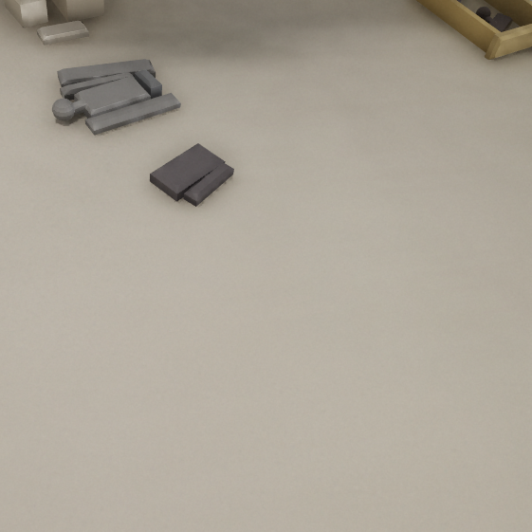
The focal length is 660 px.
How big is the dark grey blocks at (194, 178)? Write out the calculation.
True size ~ 1.7 cm
Edge pixels: (176, 157), (209, 195)
Size in pixels = sqrt((209 - 176)**2 + (195 - 157)**2) = 50 px
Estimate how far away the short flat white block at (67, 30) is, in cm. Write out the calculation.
True size ~ 1.8 cm
Edge pixels: (38, 36), (86, 27)
Size in pixels = sqrt((86 - 38)**2 + (36 - 27)**2) = 49 px
Depth = focal length * true size / size in pixels = 660 * 1.8 / 49 = 24.2 cm
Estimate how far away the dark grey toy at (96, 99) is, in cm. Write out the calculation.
True size ~ 3.9 cm
Edge pixels: (53, 105), (162, 91)
Size in pixels = sqrt((162 - 53)**2 + (105 - 91)**2) = 110 px
Depth = focal length * true size / size in pixels = 660 * 3.9 / 110 = 23.4 cm
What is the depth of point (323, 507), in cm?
14.6
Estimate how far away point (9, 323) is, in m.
0.168
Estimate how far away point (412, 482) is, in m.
0.152
